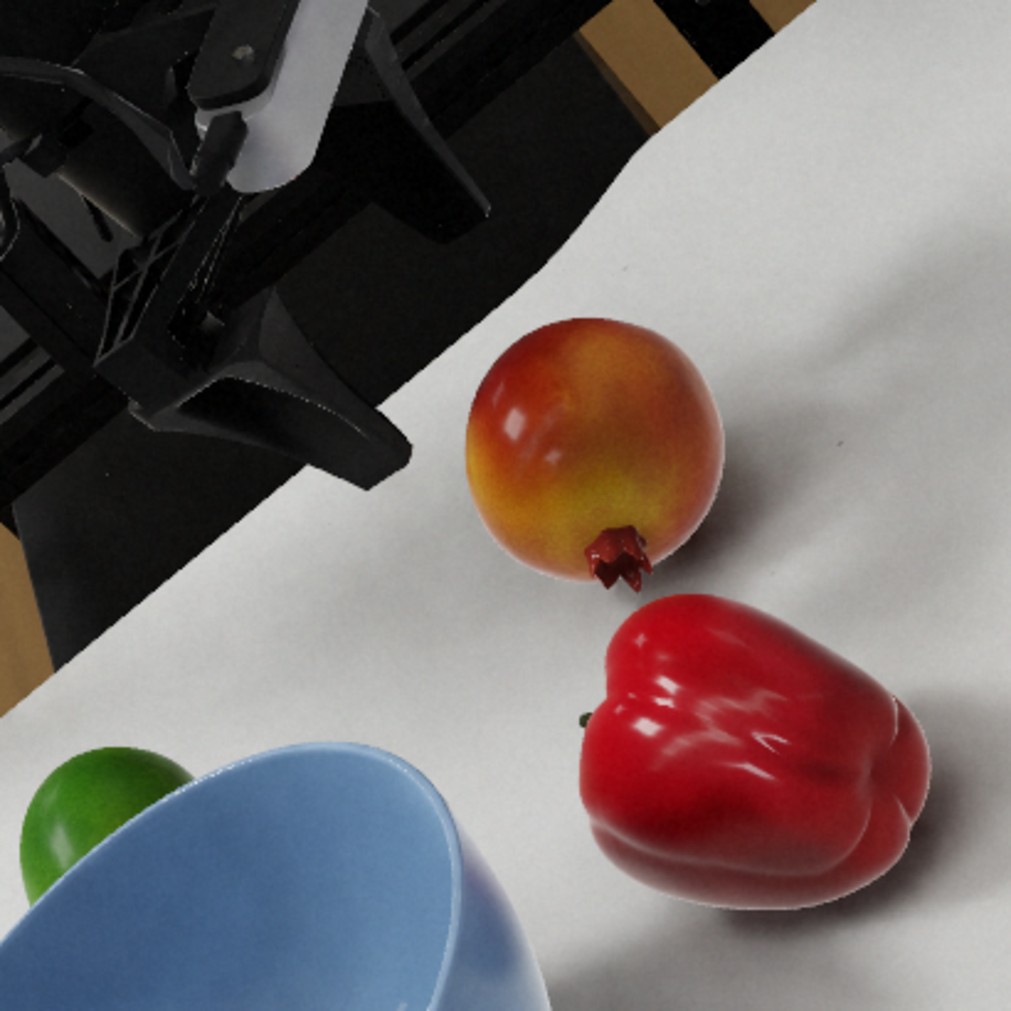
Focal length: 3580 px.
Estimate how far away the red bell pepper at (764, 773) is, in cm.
91.9
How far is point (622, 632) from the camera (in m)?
0.938
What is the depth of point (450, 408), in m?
1.239
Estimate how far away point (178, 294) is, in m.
0.981
